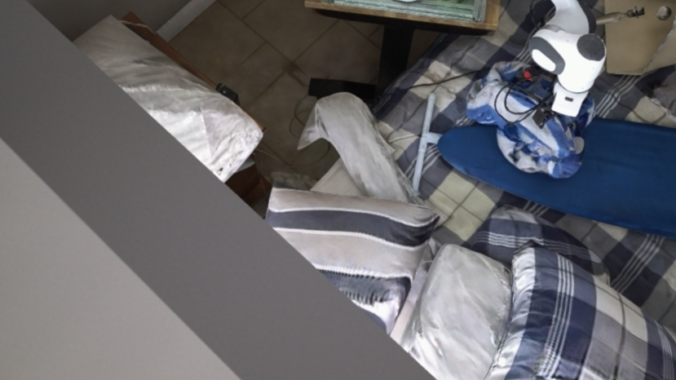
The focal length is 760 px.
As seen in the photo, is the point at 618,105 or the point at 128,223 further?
the point at 618,105

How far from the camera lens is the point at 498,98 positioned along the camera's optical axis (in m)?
2.212

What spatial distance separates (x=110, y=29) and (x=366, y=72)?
48.38 inches

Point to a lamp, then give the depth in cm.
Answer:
[670, 36], 222.4 cm

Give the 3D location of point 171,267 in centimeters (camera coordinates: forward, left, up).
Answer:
(76.3, 16.7, -7.8)

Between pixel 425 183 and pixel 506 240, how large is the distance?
32.2 centimetres

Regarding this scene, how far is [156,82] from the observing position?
2.193m

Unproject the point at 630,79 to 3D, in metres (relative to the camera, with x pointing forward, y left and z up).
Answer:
(2.434, -0.920, 0.347)

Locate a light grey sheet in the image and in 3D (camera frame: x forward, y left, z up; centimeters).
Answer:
(369,161), at (230.7, -9.6, 8.7)

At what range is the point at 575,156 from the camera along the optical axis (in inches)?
87.09

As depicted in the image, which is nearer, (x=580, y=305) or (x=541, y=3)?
(x=580, y=305)

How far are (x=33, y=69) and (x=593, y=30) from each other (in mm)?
1443

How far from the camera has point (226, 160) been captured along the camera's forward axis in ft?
7.093

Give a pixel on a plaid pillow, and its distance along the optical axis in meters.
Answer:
[624,355], 1.833 meters

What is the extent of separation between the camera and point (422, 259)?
2233mm

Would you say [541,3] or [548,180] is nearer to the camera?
[548,180]

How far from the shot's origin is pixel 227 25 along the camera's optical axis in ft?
10.822

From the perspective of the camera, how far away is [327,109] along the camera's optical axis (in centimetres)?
241.2

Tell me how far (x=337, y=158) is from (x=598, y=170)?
3.646 feet

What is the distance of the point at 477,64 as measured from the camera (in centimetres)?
247.4
